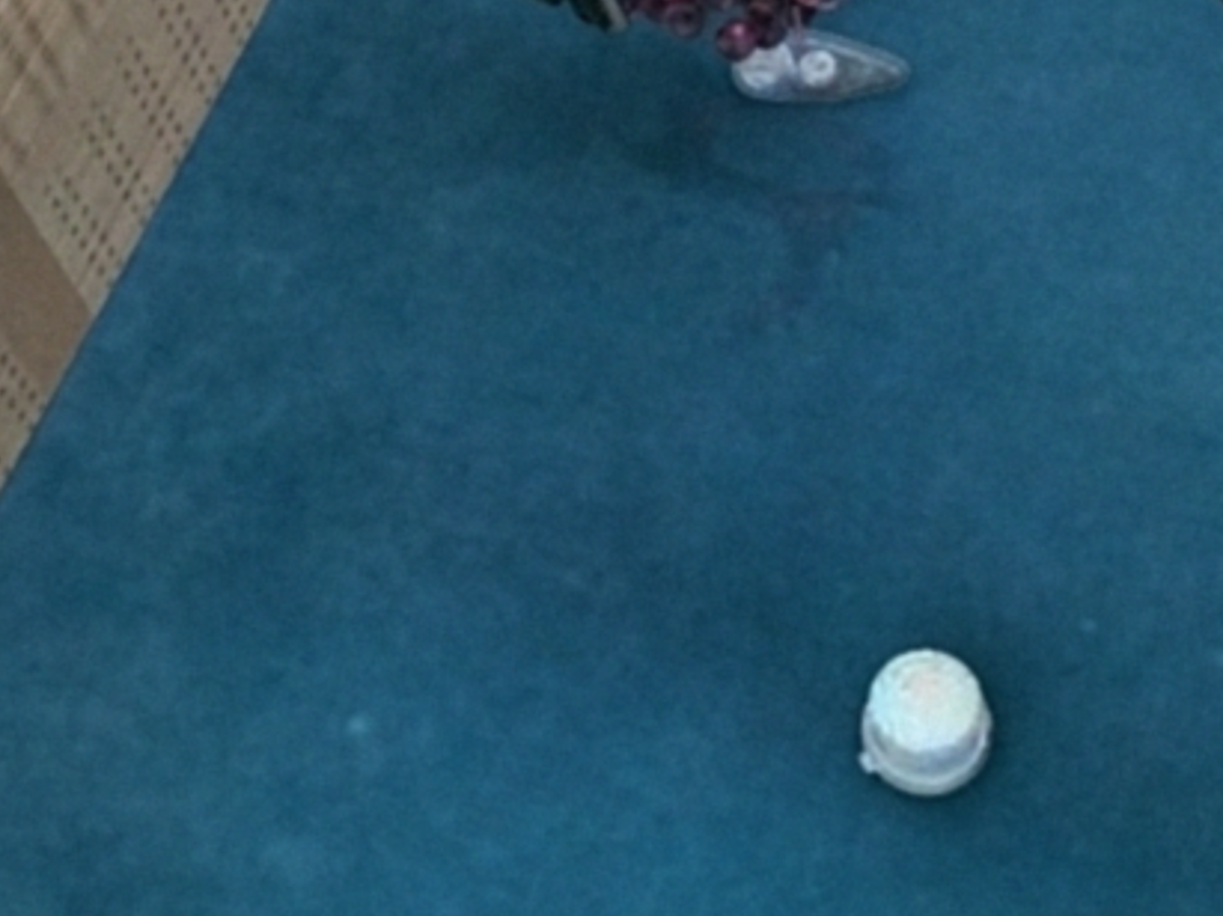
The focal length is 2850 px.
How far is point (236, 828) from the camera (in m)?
1.28
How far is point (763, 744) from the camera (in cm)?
126.2
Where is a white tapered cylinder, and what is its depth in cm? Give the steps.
Location: (917, 709)
Edge pixels: (926, 651), (926, 785)
Span in the image = 785 - 651 = 134 px
True span ~ 5.9 cm
Depth = focal length * true span / span in the image = 2850 * 5.9 / 134 = 125.5 cm
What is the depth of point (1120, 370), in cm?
130.6
